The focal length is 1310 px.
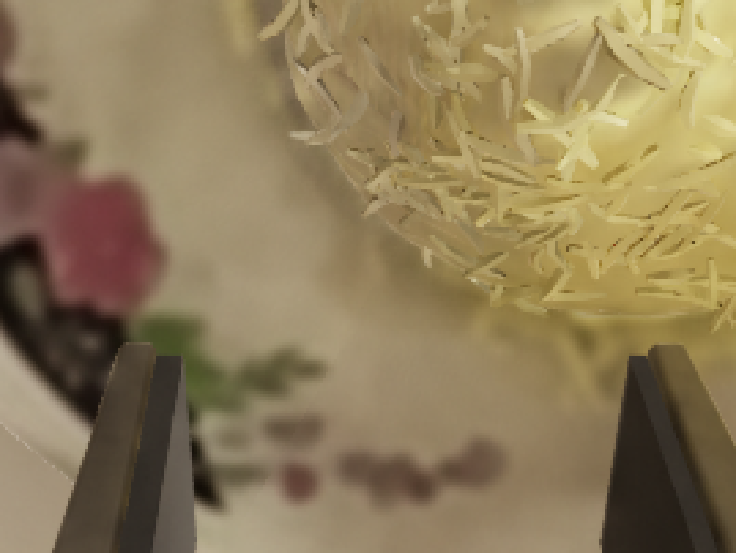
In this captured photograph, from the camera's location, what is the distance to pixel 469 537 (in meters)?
0.220

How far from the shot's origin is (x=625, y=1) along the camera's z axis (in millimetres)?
155

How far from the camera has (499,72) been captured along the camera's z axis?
162mm

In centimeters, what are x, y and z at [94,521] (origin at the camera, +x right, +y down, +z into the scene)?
(-2.5, 2.3, 11.9)

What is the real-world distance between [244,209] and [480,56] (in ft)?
0.180

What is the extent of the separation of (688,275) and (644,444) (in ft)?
0.231

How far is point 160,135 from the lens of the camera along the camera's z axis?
0.194m

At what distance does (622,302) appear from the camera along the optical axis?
8.34 inches

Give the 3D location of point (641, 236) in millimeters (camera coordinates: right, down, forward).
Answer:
(41, -6, 196)

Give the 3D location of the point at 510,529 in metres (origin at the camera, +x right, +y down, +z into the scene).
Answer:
(0.024, 0.043, 0.220)

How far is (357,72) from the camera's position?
182 mm

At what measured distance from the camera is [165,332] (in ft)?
0.663

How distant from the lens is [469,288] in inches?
8.56

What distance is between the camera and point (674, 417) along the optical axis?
13.6 cm
